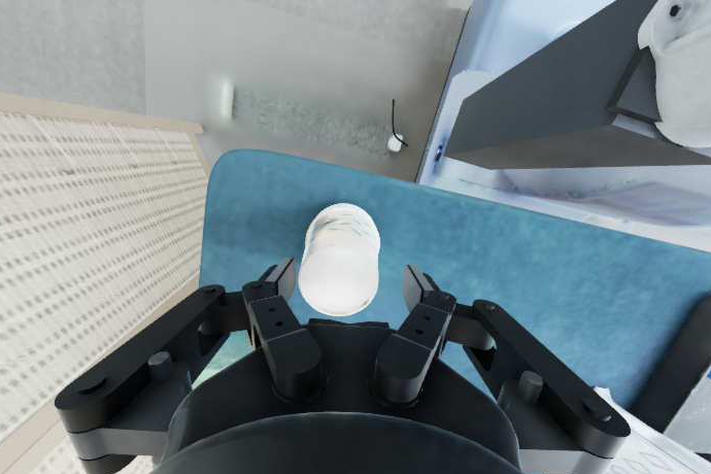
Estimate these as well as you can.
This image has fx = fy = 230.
Q1. How far in front of the end effector tip, along its axis, is the point at 527,122?
A. 101 cm B. 12 cm C. 24 cm D. 49 cm
A1. C

Q2. In the hand cam, gripper up or down to aim squarely at the point at 676,467?
A. down B. up
A2. A

Q3. Q: in the gripper's own frame, how should the end effector translate to align with the point at 527,122?
A. right 26 cm, up 13 cm B. left 26 cm, down 13 cm C. right 26 cm, down 13 cm D. left 26 cm, up 13 cm
A3. A

